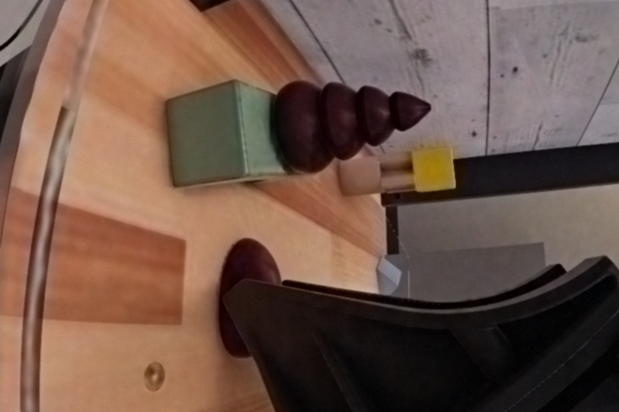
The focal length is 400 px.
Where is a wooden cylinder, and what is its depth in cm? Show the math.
Location: (359, 173)
Opposite edges: (340, 179), (380, 174)
Apparent span = sqrt((380 - 340)^2 + (179 - 174)^2) = 40 px
Physical span: about 3.0 cm
Distance = focal length * physical span / apparent span = 400 * 3.0 / 40 = 30.0 cm
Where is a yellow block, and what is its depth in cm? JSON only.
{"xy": [432, 161], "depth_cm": 26.7}
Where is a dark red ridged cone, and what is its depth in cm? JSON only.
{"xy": [329, 129], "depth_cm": 12.5}
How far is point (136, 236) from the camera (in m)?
0.111
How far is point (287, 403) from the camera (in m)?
0.115
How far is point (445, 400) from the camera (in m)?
0.098
